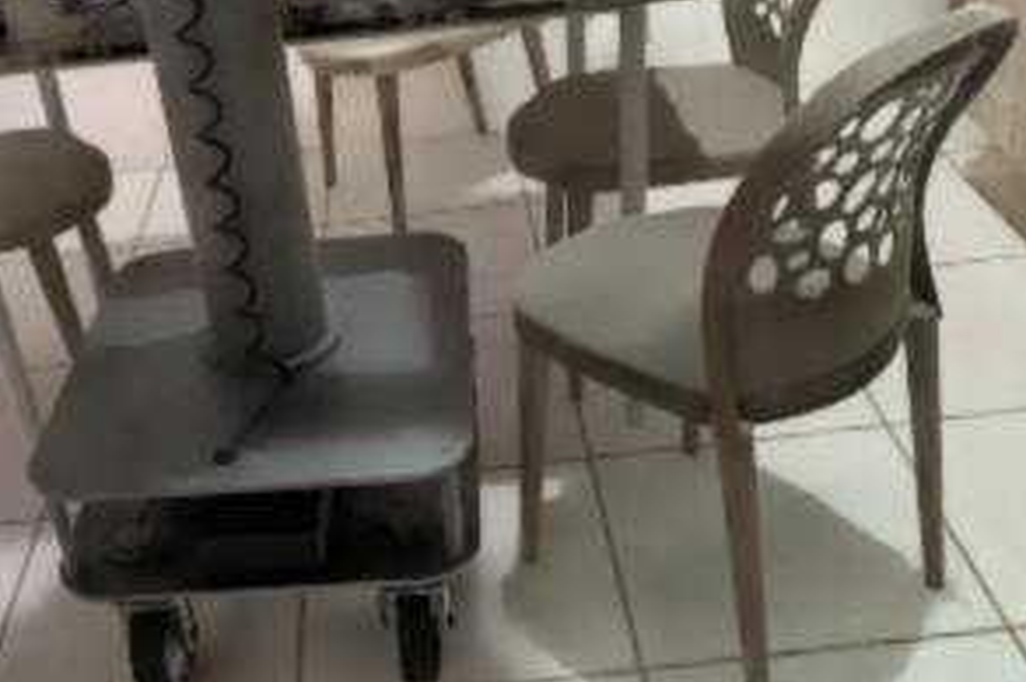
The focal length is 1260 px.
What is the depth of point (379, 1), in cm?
168.3
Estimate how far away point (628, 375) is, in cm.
148.7
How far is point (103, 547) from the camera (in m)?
1.609
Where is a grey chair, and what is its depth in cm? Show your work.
Position in the image: (646, 309)
Endpoints: (514, 324), (938, 381)
Size in the image = sqrt((938 - 514)^2 + (381 - 324)^2) = 428 px
Actual size: about 54.6 cm
Depth = focal length * actual size / size in the image = 1260 * 54.6 / 428 = 160.7 cm
